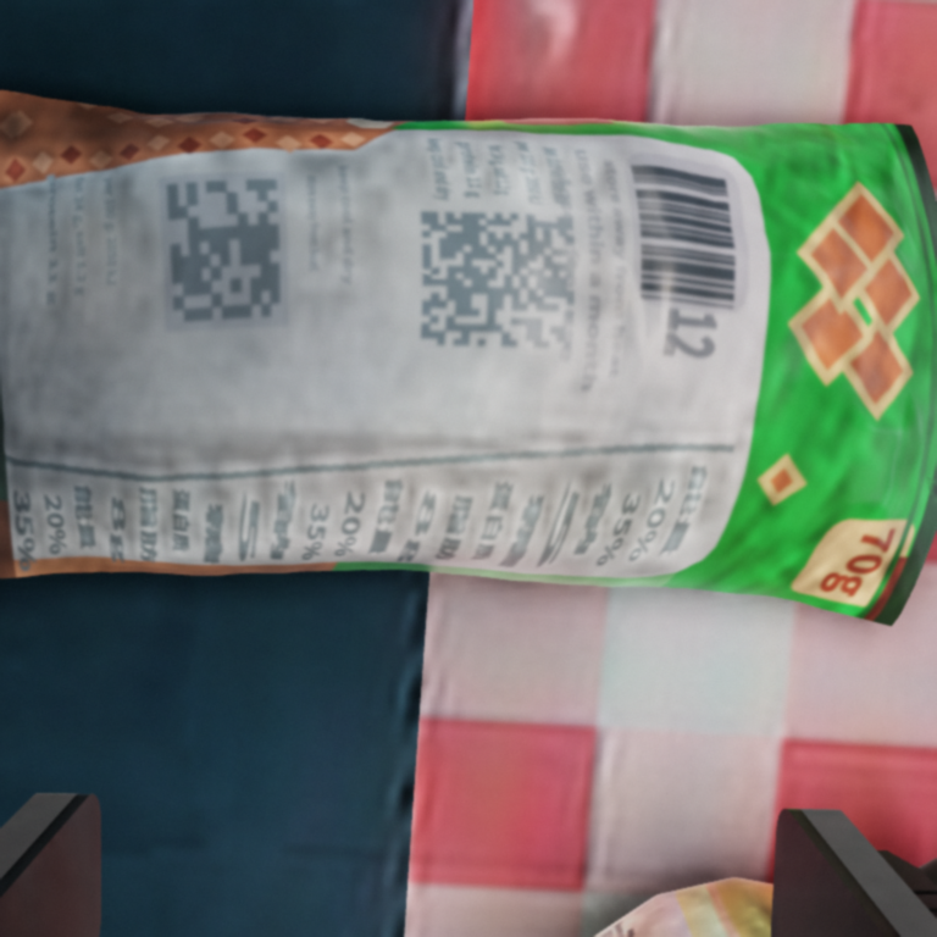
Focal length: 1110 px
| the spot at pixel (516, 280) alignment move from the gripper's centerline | 1cm to the right, 8cm up |
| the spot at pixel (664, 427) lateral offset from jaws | 4cm to the right |
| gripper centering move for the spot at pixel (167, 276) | 5cm to the left, 8cm up |
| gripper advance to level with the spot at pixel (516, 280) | 6cm |
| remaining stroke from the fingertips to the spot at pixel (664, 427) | 7cm |
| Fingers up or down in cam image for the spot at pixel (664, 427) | Up |
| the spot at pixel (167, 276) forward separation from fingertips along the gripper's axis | 7cm |
